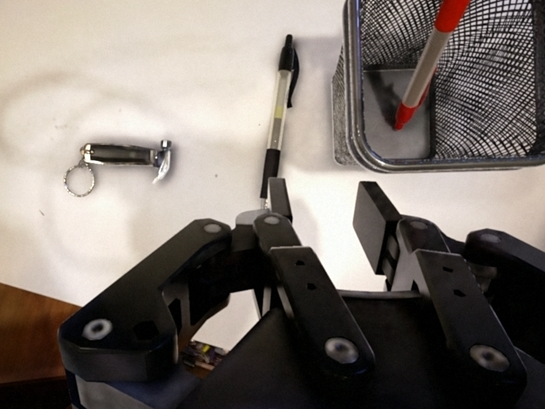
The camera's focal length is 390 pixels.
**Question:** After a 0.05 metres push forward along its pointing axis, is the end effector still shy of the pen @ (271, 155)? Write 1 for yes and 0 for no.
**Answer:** 1

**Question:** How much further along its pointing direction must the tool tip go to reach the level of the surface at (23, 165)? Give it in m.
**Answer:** 0.14 metres

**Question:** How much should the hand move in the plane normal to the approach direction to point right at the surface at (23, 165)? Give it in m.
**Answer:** Left: 0.21 metres, down: 0.04 metres

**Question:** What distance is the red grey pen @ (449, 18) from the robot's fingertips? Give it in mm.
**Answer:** 117 millimetres

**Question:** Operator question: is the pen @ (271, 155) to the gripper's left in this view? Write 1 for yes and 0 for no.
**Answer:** 1

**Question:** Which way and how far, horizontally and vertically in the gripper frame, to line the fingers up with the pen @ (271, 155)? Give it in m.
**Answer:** Left: 0.01 metres, down: 0.02 metres

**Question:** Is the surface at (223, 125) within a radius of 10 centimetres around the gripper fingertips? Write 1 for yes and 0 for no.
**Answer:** 0

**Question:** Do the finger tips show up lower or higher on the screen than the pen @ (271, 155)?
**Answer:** Lower

